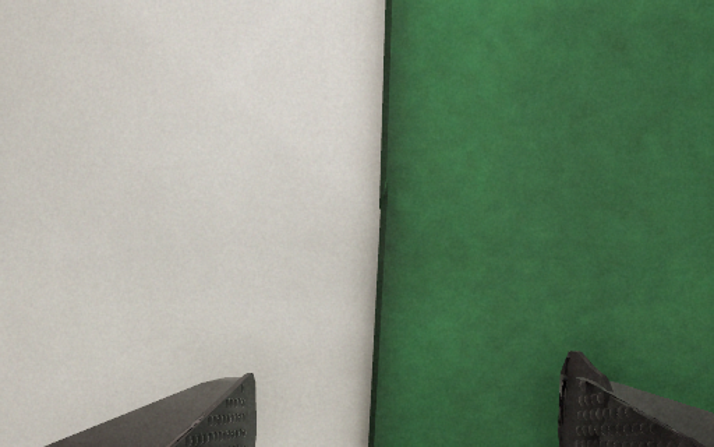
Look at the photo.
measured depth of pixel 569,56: 4.0 inches.
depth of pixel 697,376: 4.4 inches.
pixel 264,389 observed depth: 5.0 inches.
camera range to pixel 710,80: 4.0 inches.
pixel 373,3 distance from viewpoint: 4.2 inches.
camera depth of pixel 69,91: 4.6 inches.
